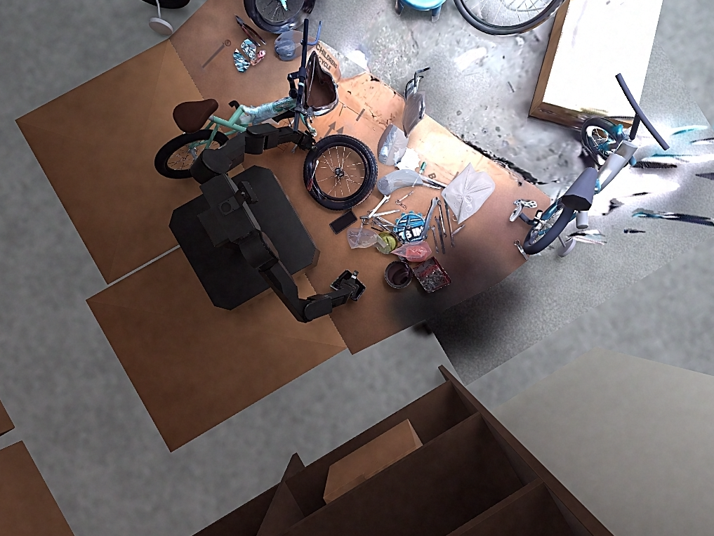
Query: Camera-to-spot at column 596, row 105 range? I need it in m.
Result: Maybe 2.05 m.
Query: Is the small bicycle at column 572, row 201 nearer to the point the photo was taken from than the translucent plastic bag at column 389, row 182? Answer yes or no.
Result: yes
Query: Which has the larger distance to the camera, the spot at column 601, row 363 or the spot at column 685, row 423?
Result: Probably the spot at column 601, row 363.
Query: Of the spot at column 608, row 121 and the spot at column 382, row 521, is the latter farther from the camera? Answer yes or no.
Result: no
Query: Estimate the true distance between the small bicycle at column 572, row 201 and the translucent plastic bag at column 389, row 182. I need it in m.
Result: I'd say 0.95 m.
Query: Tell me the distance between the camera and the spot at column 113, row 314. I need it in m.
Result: It's about 2.26 m away.
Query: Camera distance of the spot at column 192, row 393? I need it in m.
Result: 2.22 m from the camera.
